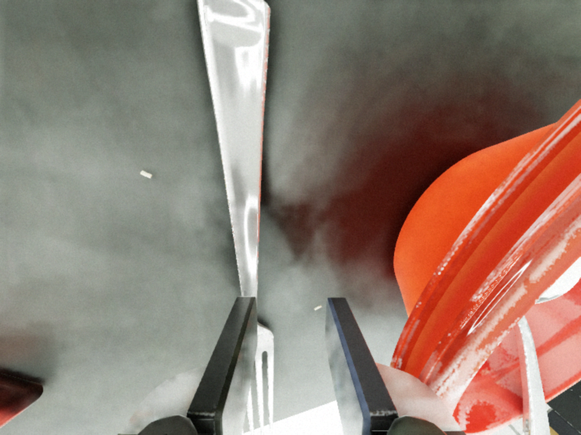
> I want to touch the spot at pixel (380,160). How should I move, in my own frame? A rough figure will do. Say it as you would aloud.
Right: four centimetres / up: six centimetres / forward: two centimetres
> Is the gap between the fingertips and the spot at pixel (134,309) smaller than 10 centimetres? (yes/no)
Yes
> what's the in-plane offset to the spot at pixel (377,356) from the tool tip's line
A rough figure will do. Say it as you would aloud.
Right: seven centimetres / down: nine centimetres
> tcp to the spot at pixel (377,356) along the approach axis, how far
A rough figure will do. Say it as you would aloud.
Six centimetres
